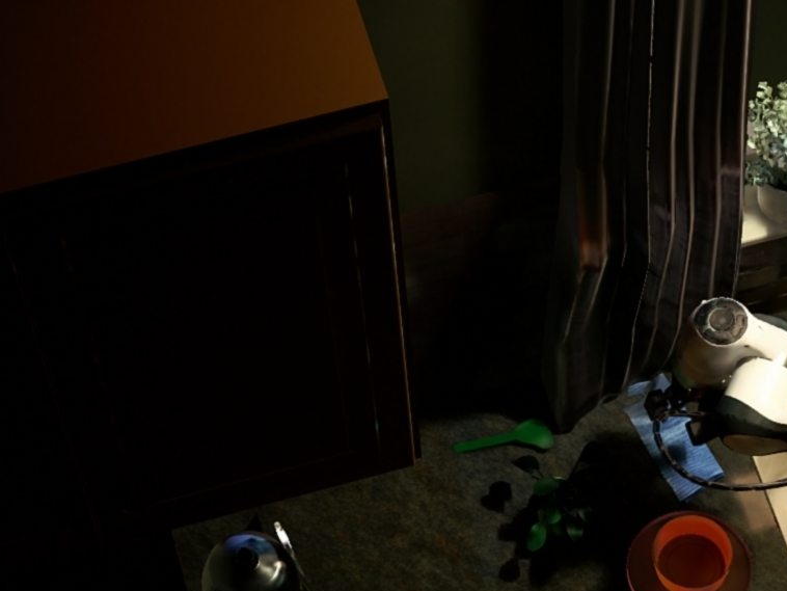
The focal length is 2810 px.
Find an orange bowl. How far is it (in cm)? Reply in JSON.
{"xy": [702, 566], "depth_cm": 411.1}
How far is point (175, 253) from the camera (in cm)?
305.7
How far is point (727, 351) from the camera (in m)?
3.740
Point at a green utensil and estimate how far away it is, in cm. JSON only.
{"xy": [535, 431], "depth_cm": 422.8}
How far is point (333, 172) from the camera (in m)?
3.028
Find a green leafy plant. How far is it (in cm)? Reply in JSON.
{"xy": [561, 498], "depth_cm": 408.5}
